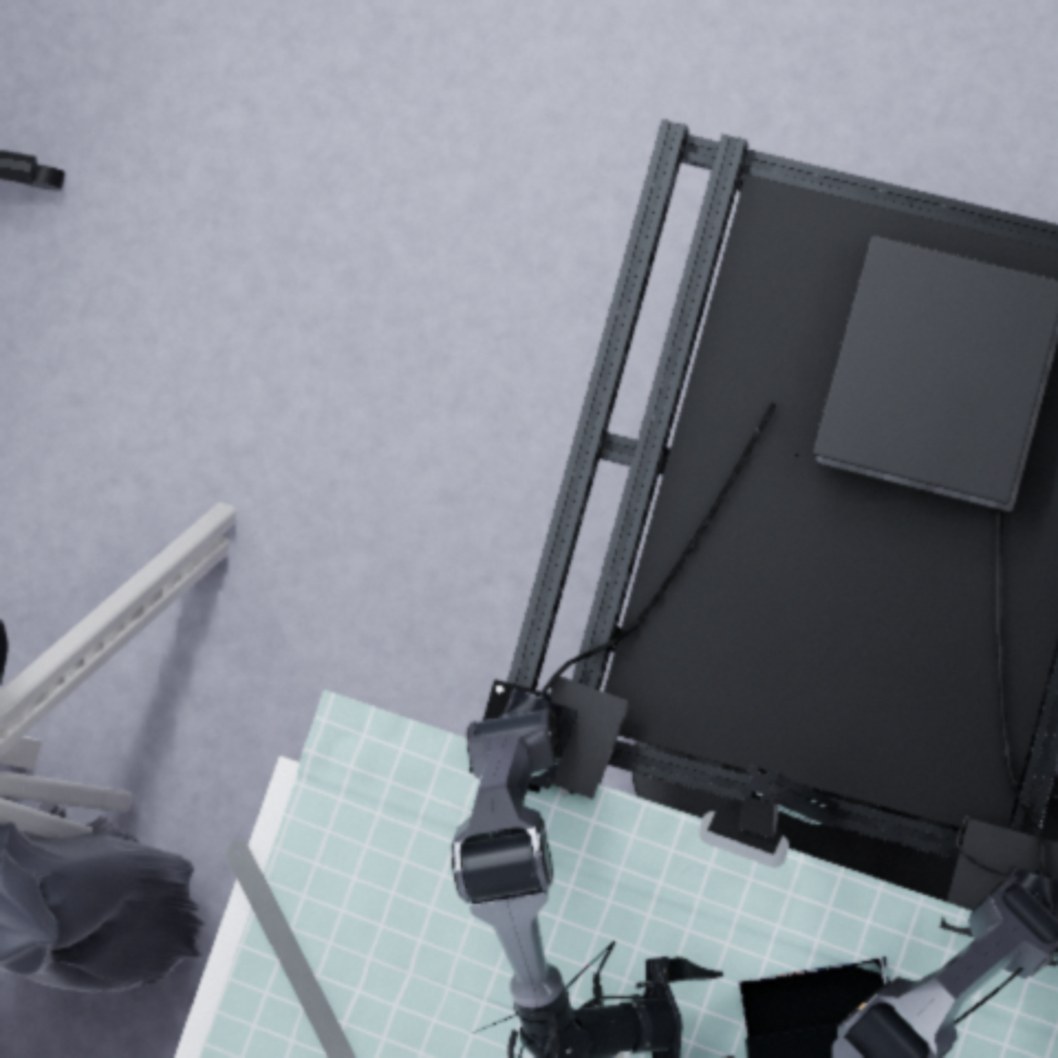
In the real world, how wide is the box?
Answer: 0.23 m
